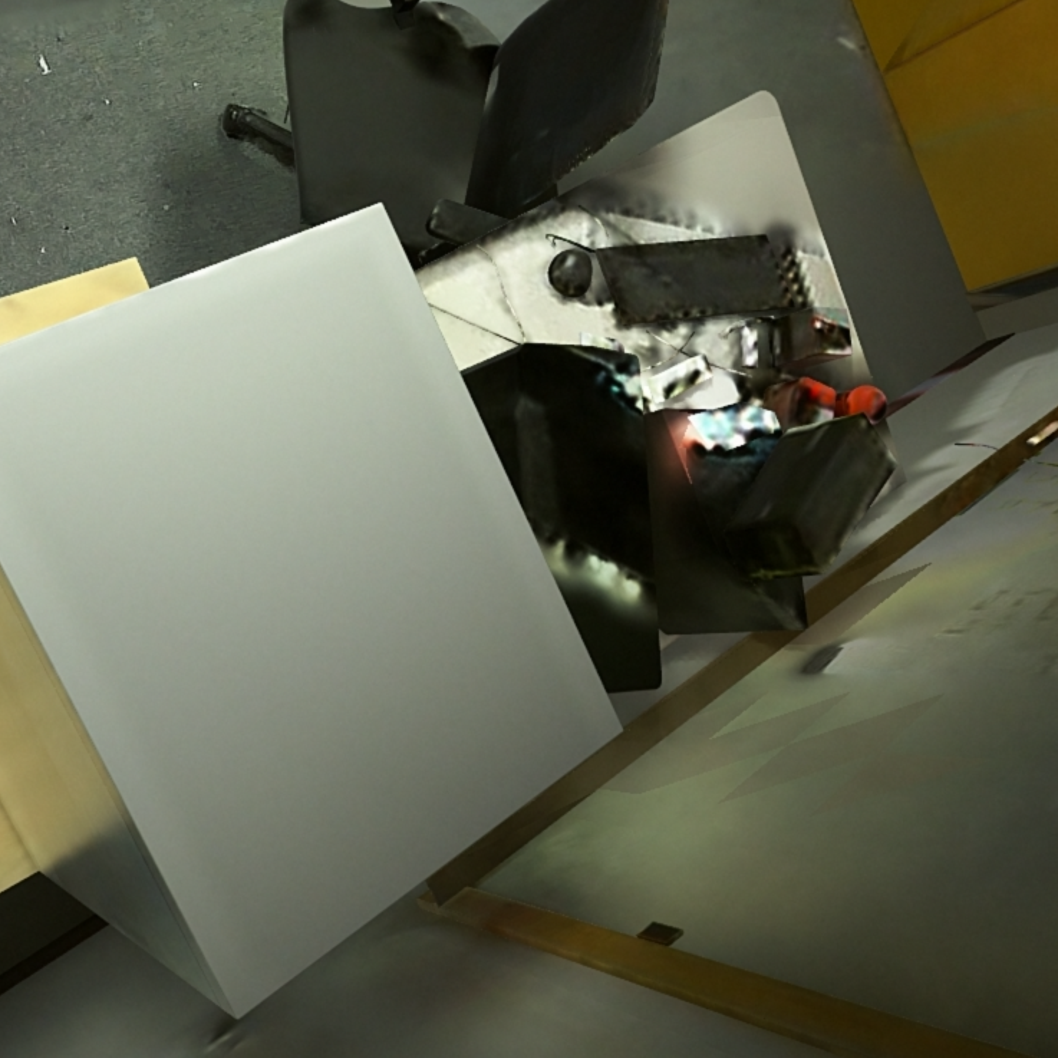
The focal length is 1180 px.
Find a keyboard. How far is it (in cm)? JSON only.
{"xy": [734, 270], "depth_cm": 226.4}
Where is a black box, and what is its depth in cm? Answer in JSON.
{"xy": [813, 507], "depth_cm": 163.8}
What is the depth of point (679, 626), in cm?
203.2
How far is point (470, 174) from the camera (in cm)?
232.7
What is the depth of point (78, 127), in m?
2.420
